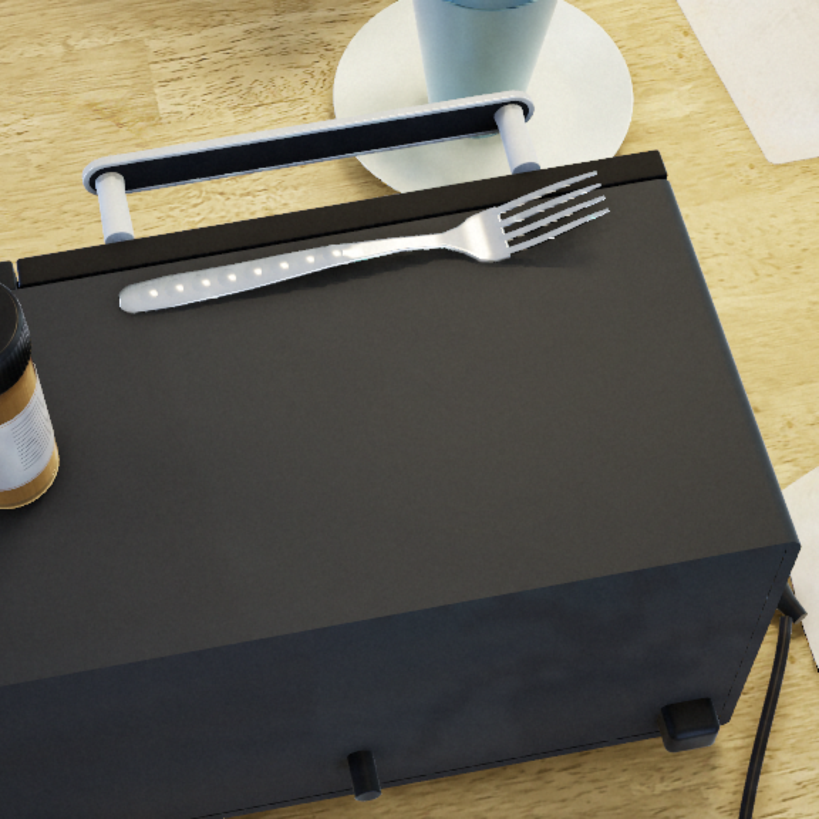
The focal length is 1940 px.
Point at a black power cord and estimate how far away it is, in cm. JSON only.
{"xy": [748, 799], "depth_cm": 90.4}
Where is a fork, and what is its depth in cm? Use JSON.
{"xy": [479, 246], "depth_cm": 83.0}
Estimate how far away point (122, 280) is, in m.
0.833
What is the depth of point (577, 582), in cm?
75.1
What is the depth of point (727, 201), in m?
1.092
